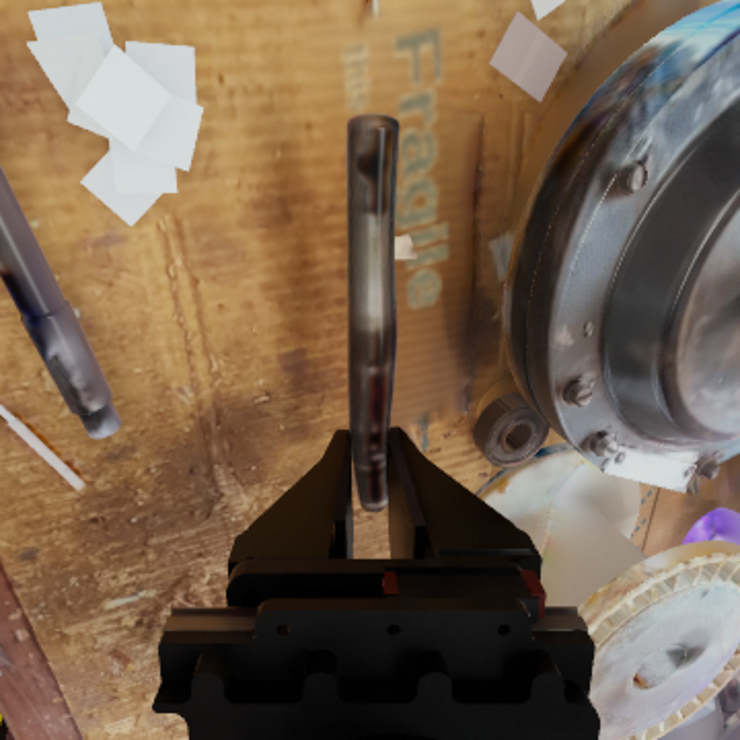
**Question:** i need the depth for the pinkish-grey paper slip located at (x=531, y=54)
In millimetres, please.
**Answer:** 208

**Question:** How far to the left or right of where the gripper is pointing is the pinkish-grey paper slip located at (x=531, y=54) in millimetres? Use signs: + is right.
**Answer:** +57

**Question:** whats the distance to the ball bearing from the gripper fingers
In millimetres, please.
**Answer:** 111

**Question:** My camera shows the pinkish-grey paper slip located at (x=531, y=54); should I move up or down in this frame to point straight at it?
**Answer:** up

